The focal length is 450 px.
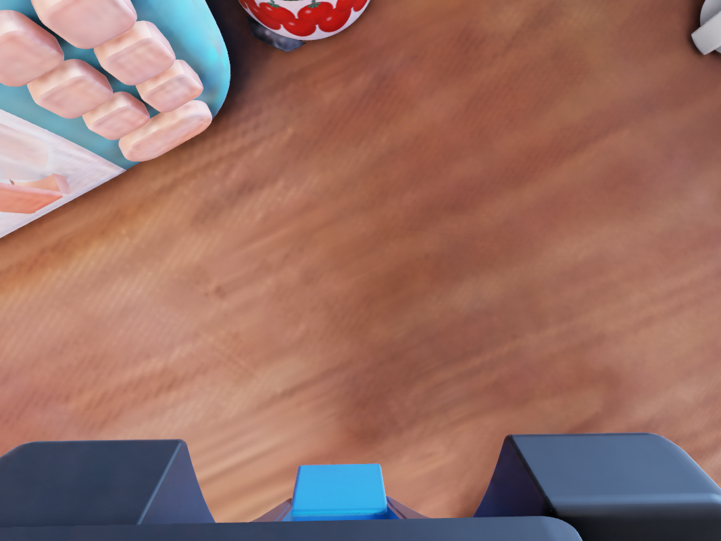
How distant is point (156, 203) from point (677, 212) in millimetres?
229

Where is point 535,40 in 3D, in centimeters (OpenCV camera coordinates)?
(7.7, -10.1, 19.9)

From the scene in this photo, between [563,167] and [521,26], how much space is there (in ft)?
0.21

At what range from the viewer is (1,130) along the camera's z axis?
0.13 metres

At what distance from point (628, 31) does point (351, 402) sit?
0.20m

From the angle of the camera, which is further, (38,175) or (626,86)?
(626,86)

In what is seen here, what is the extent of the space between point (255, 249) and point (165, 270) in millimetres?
42

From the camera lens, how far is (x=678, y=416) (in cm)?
19.6

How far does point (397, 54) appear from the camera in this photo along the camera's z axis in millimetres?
200

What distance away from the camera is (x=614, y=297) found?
7.75 inches

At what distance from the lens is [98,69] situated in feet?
0.42

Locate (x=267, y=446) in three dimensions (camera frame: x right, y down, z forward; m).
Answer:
(-0.041, 0.078, 0.197)

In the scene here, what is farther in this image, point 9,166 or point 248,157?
point 248,157

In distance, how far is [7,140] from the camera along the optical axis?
0.14 meters

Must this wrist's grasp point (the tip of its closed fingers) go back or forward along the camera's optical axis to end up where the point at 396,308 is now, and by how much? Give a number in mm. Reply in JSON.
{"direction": "forward", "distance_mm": 49}

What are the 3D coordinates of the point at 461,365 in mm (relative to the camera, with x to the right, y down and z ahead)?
(44, 42, 197)

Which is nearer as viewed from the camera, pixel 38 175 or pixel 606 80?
pixel 38 175

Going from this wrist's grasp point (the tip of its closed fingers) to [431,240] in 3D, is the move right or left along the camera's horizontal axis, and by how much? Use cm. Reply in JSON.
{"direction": "right", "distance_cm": 3.9}

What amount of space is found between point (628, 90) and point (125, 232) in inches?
9.12

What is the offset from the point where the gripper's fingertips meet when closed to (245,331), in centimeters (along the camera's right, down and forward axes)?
(-4.3, -5.2, 4.9)

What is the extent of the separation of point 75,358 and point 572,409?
0.22 m

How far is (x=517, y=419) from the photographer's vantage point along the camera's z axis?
0.20 metres

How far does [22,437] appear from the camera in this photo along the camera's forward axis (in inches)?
7.78

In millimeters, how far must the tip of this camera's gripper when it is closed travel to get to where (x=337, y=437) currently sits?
48

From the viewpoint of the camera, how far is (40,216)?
0.633 feet
